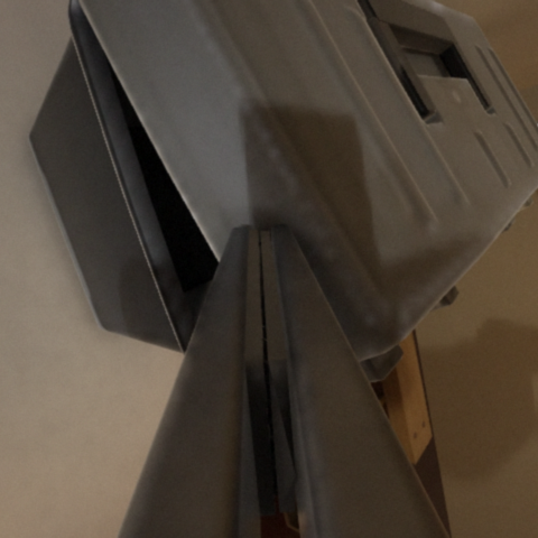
Q: How far do the fingertips need to slide left or right to match up with the point at (250, 30)? I need it in cm.
A: 0.3 left
Q: How far do the fingertips need to slide left or right to match up with the point at (117, 127)? I need it in cm.
A: 4.4 left
Q: How far do the fingertips need to slide left or right to match up with the point at (64, 391)? I need it in cm.
A: 10.0 left
Q: wrist cam: the point at (117, 127) above or below the jaws' center line, how far
I need it in cm.
A: 3.2 up
Q: what's the forward distance to the point at (64, 391) from the fingertips along the gripper's axis
I need it in cm. Number only.
A: 7.7
Q: In the gripper's frame of reference, is the point at (250, 30) up or down from the jaws' axis, and how much? I need it in cm.
A: 5.5 up
